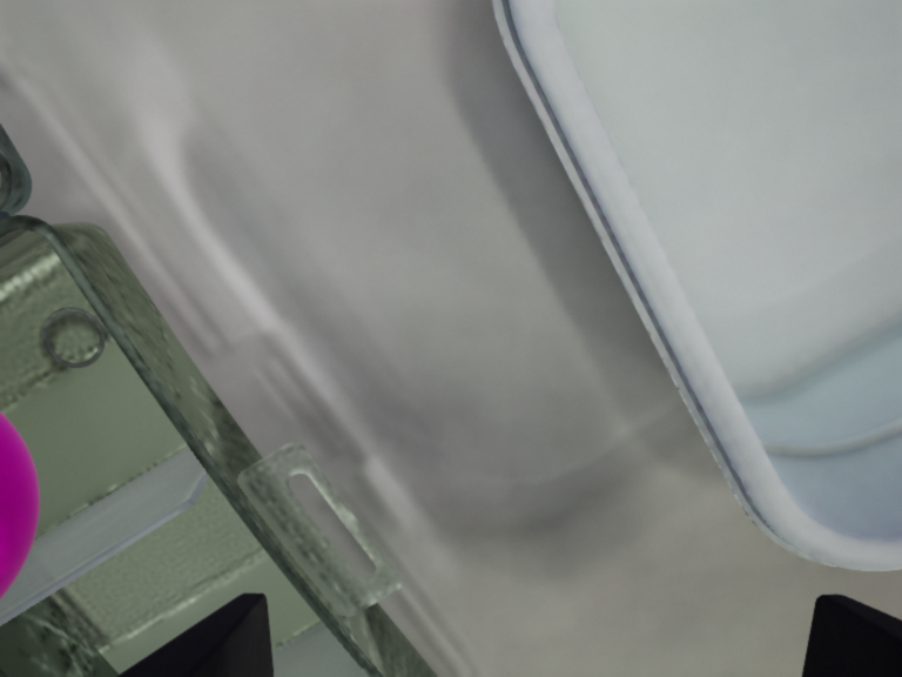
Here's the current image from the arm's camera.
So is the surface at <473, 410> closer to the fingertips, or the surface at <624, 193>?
The surface at <624, 193>.
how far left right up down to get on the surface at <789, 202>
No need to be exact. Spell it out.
Eight centimetres to the right, three centimetres up.
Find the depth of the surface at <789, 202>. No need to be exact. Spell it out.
Twenty centimetres.
